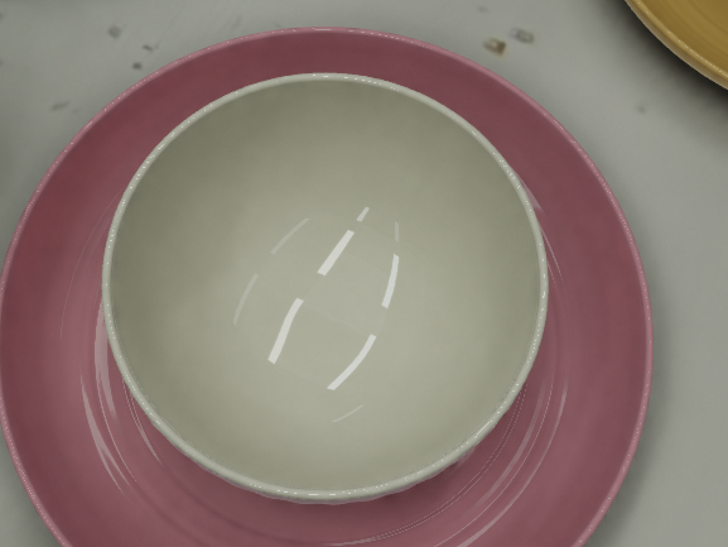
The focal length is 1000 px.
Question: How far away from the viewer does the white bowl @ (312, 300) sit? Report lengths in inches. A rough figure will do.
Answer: ~13 inches

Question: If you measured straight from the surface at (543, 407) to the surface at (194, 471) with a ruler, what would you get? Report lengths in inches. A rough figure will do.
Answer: ~4 inches

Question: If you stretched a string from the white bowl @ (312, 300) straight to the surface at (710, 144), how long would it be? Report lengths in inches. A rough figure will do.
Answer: ~6 inches

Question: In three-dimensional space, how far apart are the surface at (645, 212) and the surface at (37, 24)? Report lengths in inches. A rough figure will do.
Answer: ~9 inches

